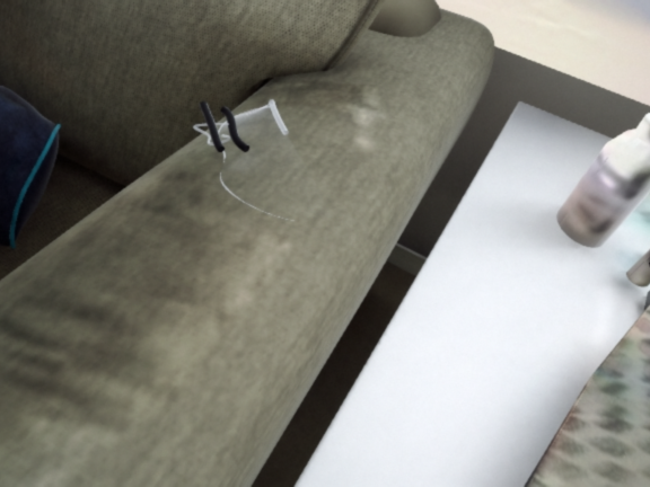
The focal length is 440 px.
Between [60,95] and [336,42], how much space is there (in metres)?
0.376

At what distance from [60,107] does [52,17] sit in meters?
0.109

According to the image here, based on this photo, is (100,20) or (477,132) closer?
(100,20)

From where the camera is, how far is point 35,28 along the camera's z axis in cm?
57.9

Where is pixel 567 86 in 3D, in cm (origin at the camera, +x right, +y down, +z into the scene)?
(43.4, -28.2, 76.4)

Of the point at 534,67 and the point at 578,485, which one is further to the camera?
the point at 534,67

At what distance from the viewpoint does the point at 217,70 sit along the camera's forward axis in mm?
507

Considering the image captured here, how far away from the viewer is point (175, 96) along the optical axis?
21.38 inches

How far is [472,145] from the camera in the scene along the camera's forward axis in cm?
93.6

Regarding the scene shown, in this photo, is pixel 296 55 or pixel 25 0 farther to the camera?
pixel 25 0

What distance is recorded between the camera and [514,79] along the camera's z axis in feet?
2.645

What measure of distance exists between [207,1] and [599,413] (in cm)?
52.8

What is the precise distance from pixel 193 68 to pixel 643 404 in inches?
21.44

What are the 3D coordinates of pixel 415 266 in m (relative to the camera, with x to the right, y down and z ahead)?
(0.260, 0.065, 1.244)

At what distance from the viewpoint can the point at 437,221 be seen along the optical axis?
44.02 inches

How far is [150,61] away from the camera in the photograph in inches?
20.91

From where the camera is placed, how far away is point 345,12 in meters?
0.466
